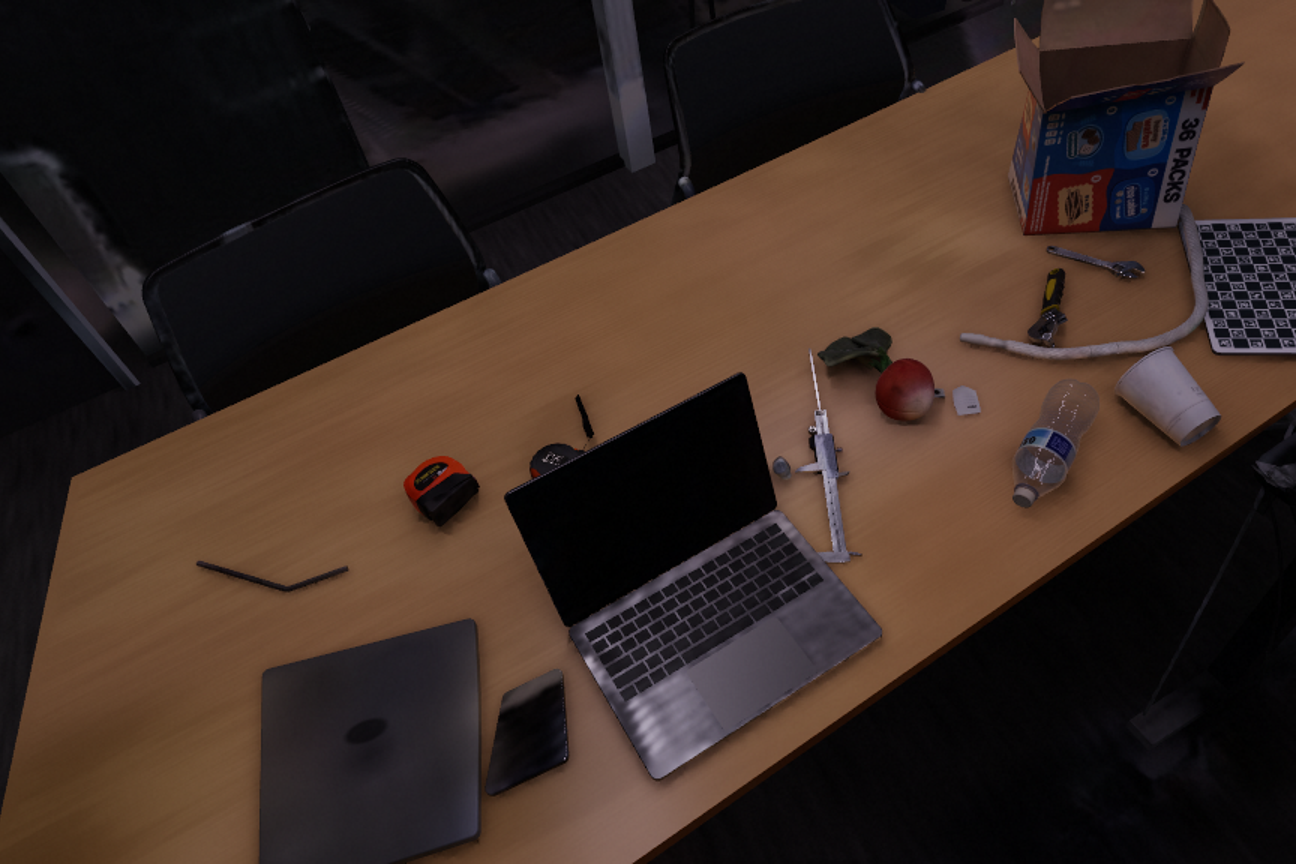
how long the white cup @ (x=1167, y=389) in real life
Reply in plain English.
It measures roughly 130 millimeters.

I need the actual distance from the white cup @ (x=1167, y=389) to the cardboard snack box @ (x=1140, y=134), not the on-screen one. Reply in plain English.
Just about 425 millimeters.

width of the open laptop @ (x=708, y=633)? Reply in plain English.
307 millimeters wide.

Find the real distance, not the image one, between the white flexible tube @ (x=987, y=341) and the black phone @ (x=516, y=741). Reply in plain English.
It's about 842 millimeters.

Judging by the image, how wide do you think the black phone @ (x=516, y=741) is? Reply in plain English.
84 millimeters, roughly.

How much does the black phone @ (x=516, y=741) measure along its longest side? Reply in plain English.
I make the black phone @ (x=516, y=741) about 121 millimeters.

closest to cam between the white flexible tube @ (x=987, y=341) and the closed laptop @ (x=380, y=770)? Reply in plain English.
Looks like the closed laptop.

